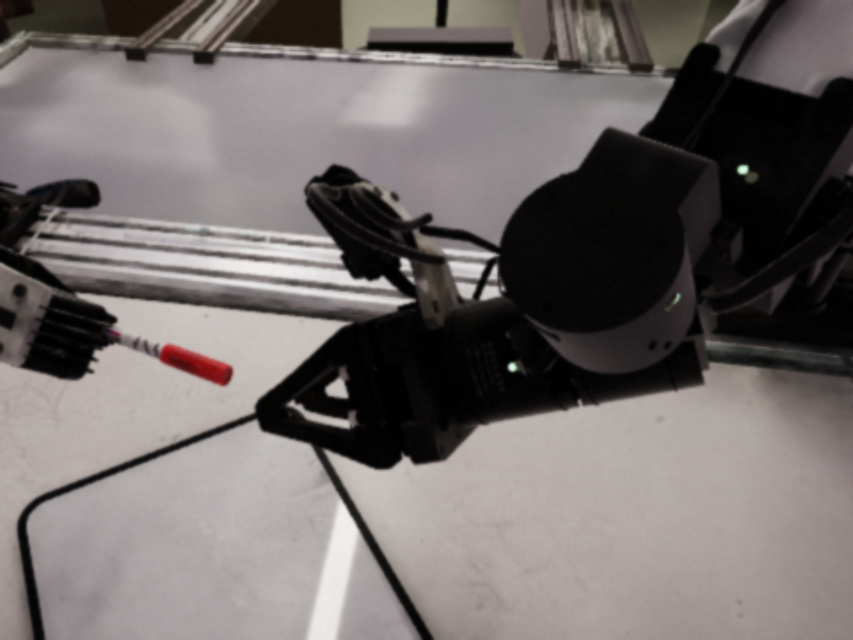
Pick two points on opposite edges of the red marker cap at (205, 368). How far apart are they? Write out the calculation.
Physical span: about 4.3 cm
Edges: (161, 352), (230, 377)
Span in pixels = sqrt((230 - 161)^2 + (377 - 352)^2) = 73 px
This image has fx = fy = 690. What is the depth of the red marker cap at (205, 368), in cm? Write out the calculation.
Distance from the camera = focal length * physical span / span in pixels = 690 * 4.3 / 73 = 40.6 cm
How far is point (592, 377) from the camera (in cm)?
28.5
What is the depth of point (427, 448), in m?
0.291
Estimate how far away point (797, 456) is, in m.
0.496
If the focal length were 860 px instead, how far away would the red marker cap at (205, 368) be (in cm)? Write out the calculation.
Distance from the camera = focal length * physical span / span in pixels = 860 * 4.3 / 73 = 50.7 cm
